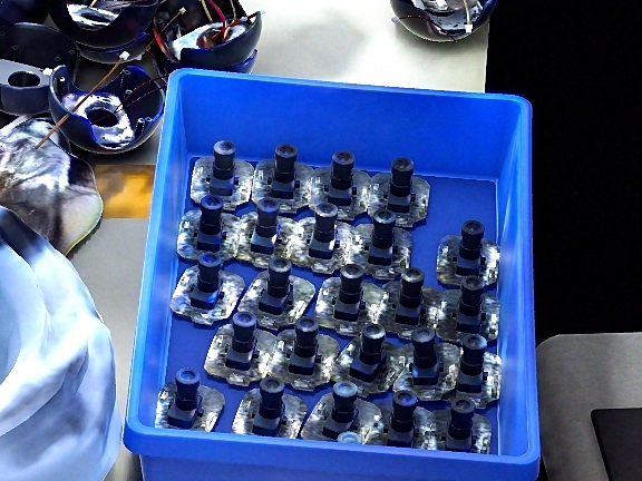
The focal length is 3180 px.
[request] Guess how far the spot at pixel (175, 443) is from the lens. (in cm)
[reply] 199 centimetres.
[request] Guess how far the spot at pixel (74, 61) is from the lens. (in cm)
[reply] 235 centimetres.
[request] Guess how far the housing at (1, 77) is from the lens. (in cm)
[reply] 235 centimetres.
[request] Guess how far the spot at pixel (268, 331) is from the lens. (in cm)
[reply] 217 centimetres.
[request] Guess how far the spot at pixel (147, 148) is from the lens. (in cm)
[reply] 232 centimetres.
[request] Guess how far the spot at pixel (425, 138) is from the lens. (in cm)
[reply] 230 centimetres.
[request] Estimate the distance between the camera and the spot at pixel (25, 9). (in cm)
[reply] 236 centimetres.
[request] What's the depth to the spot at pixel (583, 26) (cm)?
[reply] 381 centimetres.
